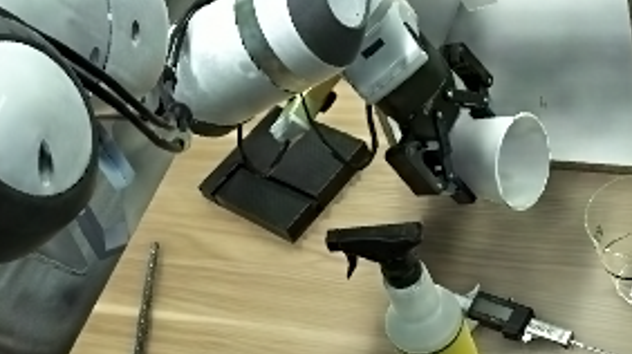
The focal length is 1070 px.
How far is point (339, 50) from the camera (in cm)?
79.9
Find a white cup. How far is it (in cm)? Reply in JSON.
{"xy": [518, 169], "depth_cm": 104.3}
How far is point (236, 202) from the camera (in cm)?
124.2
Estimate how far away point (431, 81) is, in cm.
93.9
